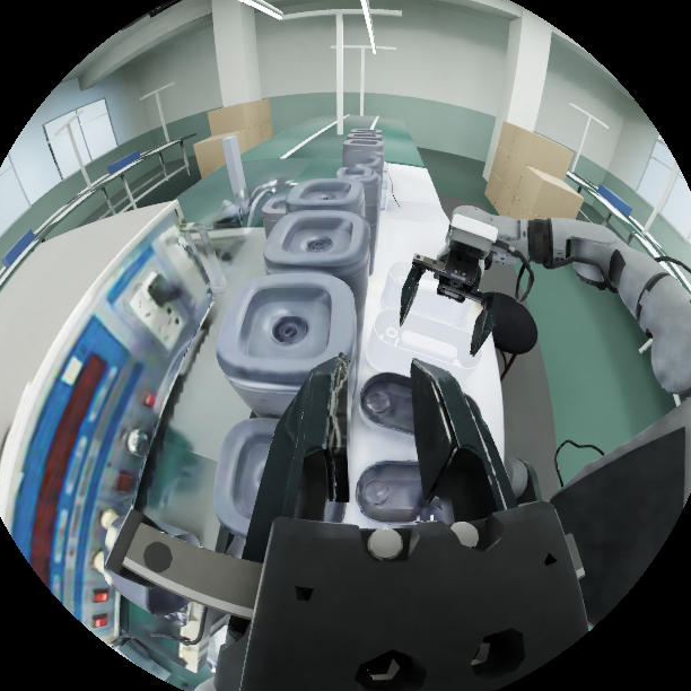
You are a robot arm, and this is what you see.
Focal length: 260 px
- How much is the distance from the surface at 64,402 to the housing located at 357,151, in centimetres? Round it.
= 54
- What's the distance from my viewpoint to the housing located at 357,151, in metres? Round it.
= 0.39
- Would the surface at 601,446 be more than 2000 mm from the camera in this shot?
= No.
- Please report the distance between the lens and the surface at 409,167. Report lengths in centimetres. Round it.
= 103
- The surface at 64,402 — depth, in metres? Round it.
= 0.11
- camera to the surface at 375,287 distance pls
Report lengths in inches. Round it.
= 21
